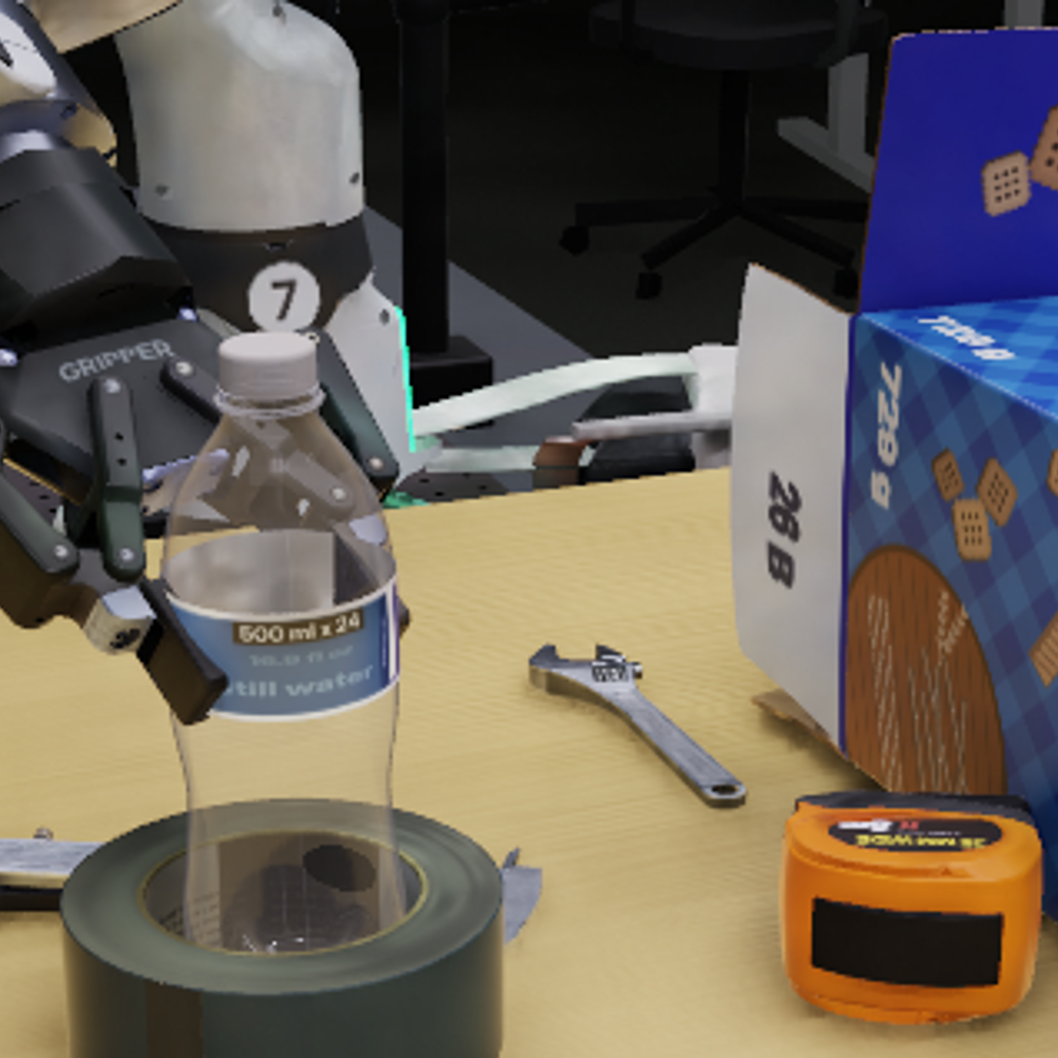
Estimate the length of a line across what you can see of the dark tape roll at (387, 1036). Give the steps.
Physical size: about 12.4 cm
Opposite edges: (63, 984), (505, 977)
Size in pixels = sqrt((505 - 63)^2 + (984 - 977)^2) = 442 px
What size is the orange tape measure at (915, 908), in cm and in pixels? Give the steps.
Physical size: about 7.9 cm
Opposite edges: (778, 908), (1041, 908)
Size in pixels = 1041 - 778 = 263 px
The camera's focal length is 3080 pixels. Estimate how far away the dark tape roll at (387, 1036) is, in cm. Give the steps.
Distance from the camera = focal length * physical size / size in pixels = 3080 * 12.4 / 442 = 86.4 cm
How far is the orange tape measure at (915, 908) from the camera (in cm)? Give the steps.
Distance from the camera = focal length * physical size / size in pixels = 3080 * 7.9 / 263 = 92.5 cm
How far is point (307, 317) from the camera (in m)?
1.50
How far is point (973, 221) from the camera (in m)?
1.02
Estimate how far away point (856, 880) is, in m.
0.90
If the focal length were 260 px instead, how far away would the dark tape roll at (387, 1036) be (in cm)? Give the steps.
Distance from the camera = focal length * physical size / size in pixels = 260 * 12.4 / 442 = 7.3 cm
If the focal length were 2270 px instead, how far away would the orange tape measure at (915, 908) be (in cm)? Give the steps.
Distance from the camera = focal length * physical size / size in pixels = 2270 * 7.9 / 263 = 68.2 cm
